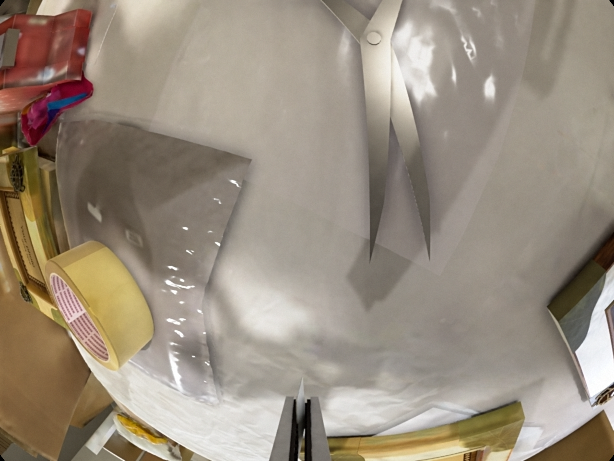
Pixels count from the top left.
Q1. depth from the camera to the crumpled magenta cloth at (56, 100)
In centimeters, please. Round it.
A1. approx. 13 centimetres

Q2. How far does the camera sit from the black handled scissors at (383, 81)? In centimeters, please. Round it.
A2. approx. 9 centimetres

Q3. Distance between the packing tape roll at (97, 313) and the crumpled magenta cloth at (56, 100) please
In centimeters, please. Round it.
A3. approx. 18 centimetres

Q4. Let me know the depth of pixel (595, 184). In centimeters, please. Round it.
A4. approx. 8 centimetres

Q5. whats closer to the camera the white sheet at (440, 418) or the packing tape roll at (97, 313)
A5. the packing tape roll

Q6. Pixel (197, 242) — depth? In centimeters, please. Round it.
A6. approx. 15 centimetres

